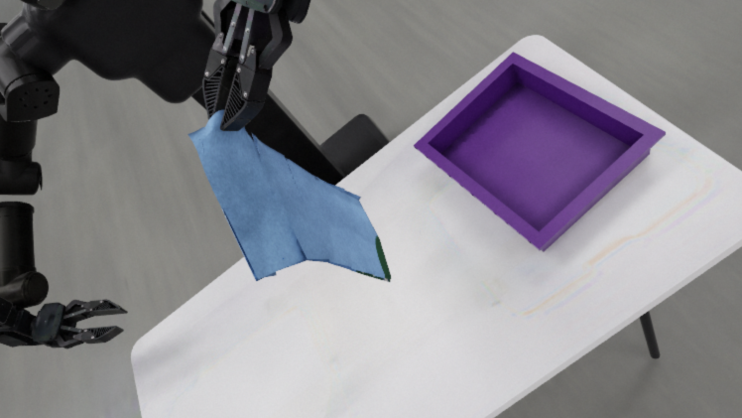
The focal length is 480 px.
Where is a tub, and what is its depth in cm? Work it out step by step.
Pixel: (519, 166)
Edges: (485, 206), (582, 88)
Size in pixels = sqrt((582 - 485)^2 + (206 - 88)^2) = 153 px
Actual size: about 28.0 cm
Depth = focal length * actual size / size in pixels = 480 * 28.0 / 153 = 87.8 cm
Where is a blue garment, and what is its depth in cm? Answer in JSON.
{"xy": [277, 222], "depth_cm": 53.8}
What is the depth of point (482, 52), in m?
2.110
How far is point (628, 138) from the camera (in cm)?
83.7
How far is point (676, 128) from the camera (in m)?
0.835
